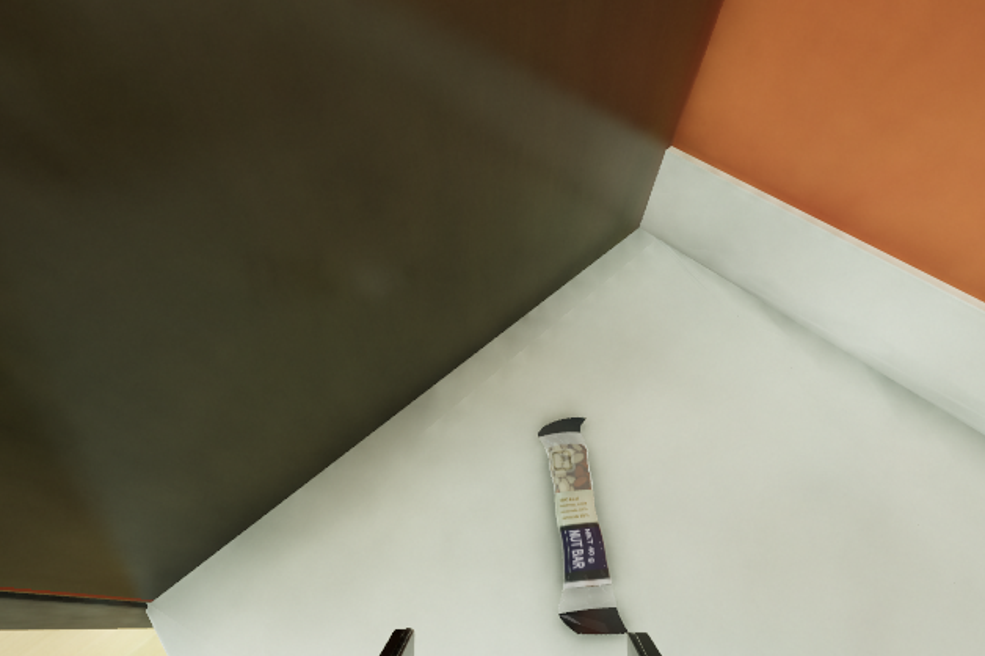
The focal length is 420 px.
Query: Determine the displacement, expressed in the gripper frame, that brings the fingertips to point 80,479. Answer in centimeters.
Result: 21.4cm left, then 5.1cm up, then 5.0cm forward
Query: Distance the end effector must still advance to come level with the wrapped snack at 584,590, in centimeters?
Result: 16.1cm
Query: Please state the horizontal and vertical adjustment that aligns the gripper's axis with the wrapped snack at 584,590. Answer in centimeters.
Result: 4.6cm right, then 4.2cm down
